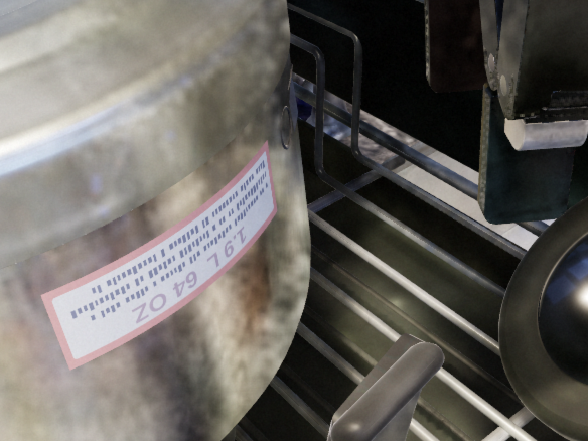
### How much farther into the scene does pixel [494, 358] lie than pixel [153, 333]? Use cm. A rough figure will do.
Estimated 20 centimetres.

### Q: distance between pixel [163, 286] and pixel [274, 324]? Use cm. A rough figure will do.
Roughly 4 centimetres in a straight line.

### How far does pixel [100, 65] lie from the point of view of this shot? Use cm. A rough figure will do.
Looks like 14 centimetres.

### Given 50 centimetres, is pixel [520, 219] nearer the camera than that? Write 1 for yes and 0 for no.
1

